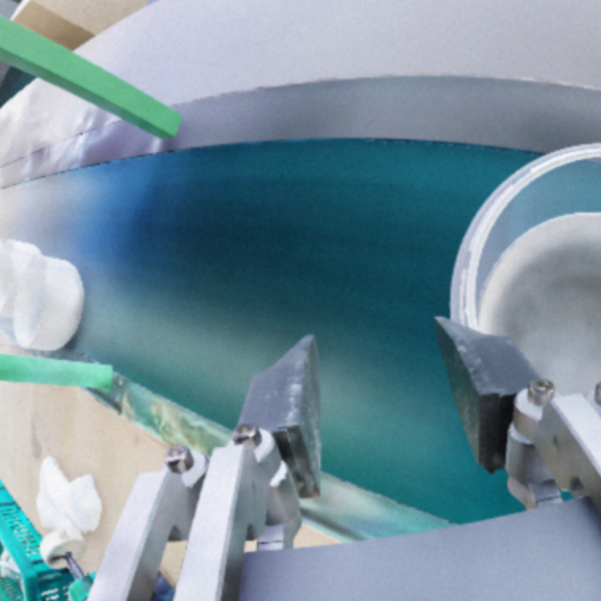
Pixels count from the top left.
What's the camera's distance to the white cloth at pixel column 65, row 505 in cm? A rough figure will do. 62 centimeters
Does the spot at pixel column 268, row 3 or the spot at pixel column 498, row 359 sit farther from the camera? The spot at pixel column 268, row 3
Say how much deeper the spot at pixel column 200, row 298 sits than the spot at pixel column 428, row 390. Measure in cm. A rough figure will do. 18 centimeters
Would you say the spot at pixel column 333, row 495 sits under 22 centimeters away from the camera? No
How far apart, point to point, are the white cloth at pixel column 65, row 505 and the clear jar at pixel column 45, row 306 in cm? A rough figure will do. 34 centimeters
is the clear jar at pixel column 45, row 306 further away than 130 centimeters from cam No
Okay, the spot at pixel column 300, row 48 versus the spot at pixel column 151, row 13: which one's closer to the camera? The spot at pixel column 300, row 48
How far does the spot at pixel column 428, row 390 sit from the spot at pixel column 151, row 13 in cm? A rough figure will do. 103 centimeters
